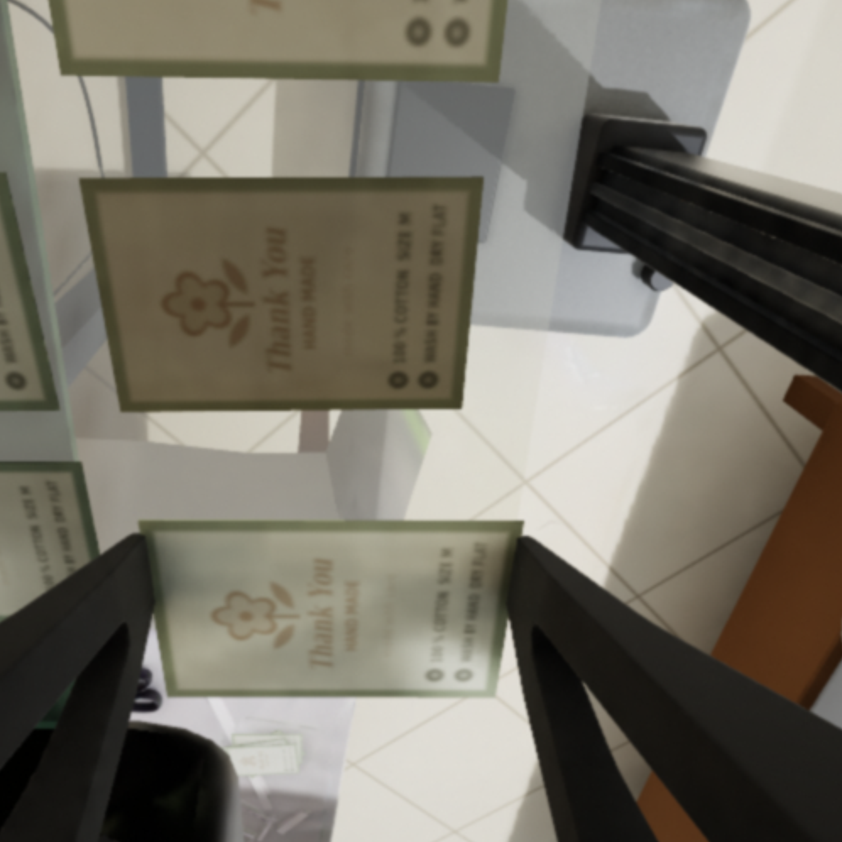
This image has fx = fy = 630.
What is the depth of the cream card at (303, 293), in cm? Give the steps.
Physical size ~ 6.4 cm
Endpoints: (99, 295), (473, 293)
Size in pixels = sqrt((473 - 99)**2 + (295 - 293)**2) = 374 px
Depth = focal length * physical size / size in pixels = 630 * 6.4 / 374 = 10.8 cm
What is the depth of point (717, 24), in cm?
76.7
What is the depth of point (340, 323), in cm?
11.0
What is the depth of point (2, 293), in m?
0.109
